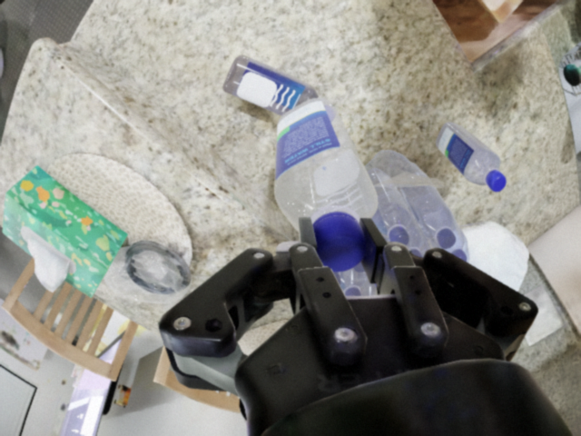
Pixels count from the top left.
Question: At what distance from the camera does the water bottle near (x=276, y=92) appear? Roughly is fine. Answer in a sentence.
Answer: Along the camera's viewing axis, the water bottle near (x=276, y=92) is 0.41 m out.

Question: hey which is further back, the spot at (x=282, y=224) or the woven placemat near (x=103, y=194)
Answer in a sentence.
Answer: Checking the spot at (x=282, y=224) against the woven placemat near (x=103, y=194), the farther from the camera turns out to be the spot at (x=282, y=224).

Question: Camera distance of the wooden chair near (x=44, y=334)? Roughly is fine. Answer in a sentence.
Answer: The scene depth at the wooden chair near (x=44, y=334) is 0.66 m.

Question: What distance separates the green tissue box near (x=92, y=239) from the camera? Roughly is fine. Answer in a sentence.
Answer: From where the picture was taken, the green tissue box near (x=92, y=239) is about 0.43 m away.

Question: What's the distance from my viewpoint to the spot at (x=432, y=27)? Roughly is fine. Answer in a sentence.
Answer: From where the picture was taken, the spot at (x=432, y=27) is about 0.39 m away.

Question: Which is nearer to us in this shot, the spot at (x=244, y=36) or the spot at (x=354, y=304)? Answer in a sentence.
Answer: Between the spot at (x=354, y=304) and the spot at (x=244, y=36), the nearer to the camera turns out to be the spot at (x=354, y=304).

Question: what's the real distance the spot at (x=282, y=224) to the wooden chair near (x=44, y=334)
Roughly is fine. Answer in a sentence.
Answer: Measured in 3D, the distance from the spot at (x=282, y=224) to the wooden chair near (x=44, y=334) is 0.84 m.

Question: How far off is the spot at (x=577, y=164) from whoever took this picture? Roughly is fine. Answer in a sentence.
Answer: The camera sees the spot at (x=577, y=164) at a depth of 0.53 m.

